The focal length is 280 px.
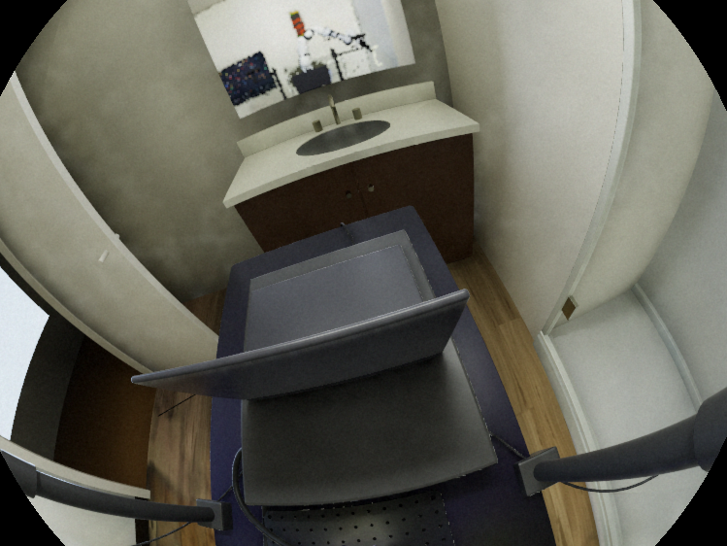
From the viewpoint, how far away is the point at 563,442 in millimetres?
791

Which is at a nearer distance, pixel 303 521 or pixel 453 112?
pixel 303 521

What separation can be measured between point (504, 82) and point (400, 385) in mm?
1014

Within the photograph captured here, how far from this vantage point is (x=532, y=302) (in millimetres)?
1087

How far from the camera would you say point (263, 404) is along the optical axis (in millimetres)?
403

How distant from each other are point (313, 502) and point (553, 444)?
1083 millimetres

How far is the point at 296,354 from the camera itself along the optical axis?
0.648 feet

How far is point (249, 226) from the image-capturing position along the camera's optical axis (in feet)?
3.587

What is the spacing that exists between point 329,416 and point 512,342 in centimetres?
111.1

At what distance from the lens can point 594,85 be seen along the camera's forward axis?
375 mm

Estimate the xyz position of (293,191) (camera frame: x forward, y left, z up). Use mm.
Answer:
(1016, 270, 314)

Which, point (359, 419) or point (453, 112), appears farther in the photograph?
point (453, 112)

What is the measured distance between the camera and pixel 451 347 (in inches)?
15.59

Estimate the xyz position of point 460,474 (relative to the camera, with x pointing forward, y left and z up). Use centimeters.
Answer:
(27.3, -12.5, -25.7)

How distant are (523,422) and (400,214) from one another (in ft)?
3.256

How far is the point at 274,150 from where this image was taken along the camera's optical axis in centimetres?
119.9

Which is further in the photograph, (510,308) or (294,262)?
(510,308)
